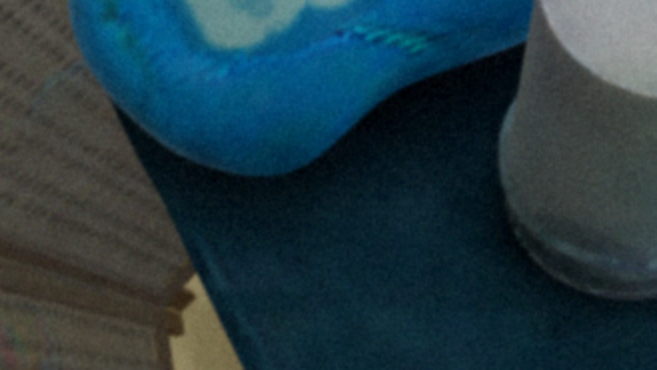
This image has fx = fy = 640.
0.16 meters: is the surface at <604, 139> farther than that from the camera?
no
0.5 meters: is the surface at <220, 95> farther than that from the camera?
no
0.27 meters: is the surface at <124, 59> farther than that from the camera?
no
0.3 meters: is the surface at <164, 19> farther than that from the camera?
no
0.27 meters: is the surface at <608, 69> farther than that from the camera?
no
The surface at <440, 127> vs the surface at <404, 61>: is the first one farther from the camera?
yes
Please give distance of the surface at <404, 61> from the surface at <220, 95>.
about 0.054 meters
